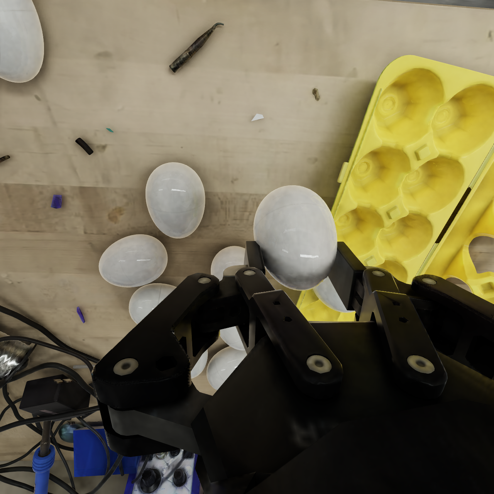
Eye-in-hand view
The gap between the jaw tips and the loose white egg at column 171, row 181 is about 10 centimetres.
